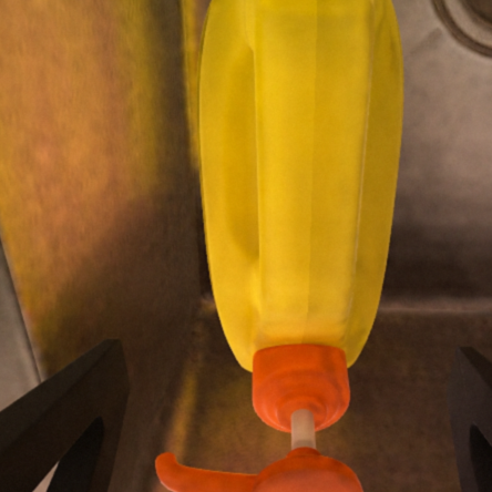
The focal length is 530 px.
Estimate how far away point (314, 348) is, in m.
0.174
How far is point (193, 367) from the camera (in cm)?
34.9
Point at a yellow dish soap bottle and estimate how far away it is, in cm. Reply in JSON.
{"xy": [306, 90], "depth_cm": 10.4}
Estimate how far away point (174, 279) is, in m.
0.323
